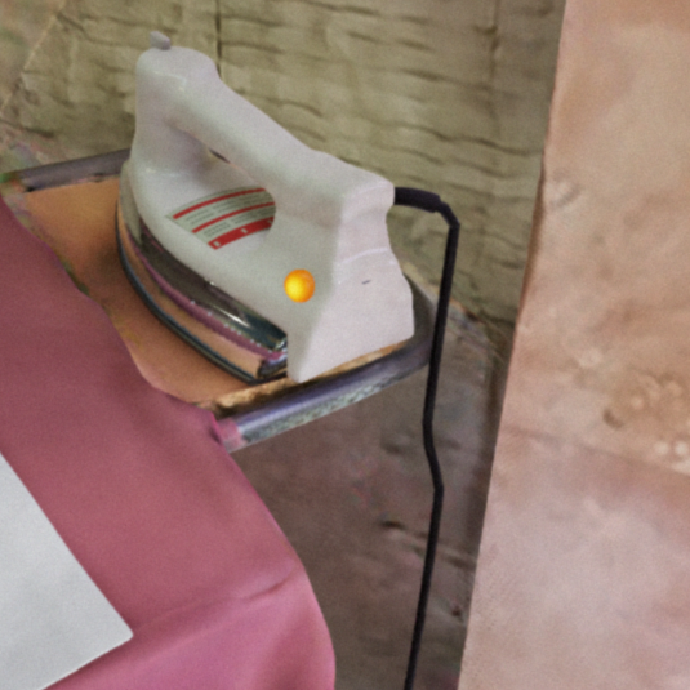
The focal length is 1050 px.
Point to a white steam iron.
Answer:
[188, 241]

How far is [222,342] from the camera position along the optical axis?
1.747 feet

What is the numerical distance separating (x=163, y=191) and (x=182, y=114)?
0.158 feet

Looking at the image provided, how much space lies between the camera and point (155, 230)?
0.570m

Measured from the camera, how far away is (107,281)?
597 mm

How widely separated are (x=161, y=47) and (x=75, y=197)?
0.441 feet

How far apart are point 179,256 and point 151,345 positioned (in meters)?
0.049

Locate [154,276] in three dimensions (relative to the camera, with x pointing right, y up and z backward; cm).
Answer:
(-10.3, 3.7, -56.2)

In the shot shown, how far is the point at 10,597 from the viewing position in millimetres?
391

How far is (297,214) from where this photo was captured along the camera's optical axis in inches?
19.72

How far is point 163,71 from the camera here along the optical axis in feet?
1.843

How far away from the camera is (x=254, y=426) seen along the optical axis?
51.3 cm

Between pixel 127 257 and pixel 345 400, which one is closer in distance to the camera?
pixel 345 400

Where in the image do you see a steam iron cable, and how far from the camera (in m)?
[415, 641], 0.686 m

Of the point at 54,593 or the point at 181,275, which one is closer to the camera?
the point at 54,593

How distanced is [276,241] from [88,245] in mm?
164

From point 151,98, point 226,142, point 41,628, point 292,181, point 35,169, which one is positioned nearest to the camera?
point 41,628

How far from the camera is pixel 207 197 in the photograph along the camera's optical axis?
57.6 centimetres

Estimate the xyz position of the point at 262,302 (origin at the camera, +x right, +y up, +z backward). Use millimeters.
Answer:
(-41, 21, -512)
